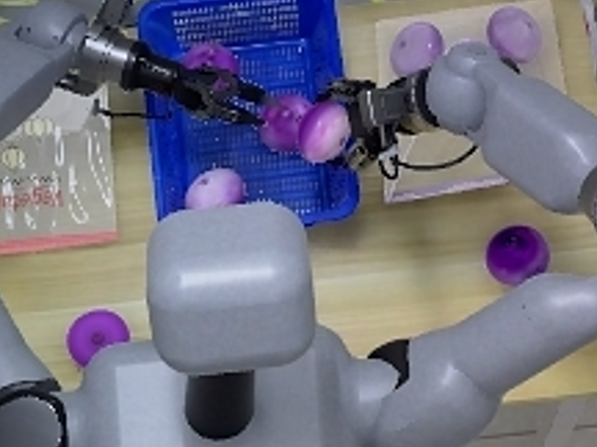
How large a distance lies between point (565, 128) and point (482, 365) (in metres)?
0.258

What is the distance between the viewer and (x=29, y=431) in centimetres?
189.6

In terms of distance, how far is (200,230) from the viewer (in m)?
1.640

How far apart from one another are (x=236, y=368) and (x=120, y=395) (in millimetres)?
303

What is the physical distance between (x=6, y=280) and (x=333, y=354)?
666 millimetres

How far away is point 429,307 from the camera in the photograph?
7.844ft

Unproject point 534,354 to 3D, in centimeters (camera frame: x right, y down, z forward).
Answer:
(23.8, 13.2, 183.6)

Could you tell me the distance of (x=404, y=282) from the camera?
7.888ft

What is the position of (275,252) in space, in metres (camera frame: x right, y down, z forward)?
(-0.021, 0.026, 1.597)

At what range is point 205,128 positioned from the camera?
8.140 ft

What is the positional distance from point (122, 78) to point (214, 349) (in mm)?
748

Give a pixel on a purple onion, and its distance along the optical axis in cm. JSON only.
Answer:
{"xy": [321, 128], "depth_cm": 224.0}

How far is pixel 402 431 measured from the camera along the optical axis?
1889 mm

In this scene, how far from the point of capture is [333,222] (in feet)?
7.997

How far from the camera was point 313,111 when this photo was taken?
7.383 feet
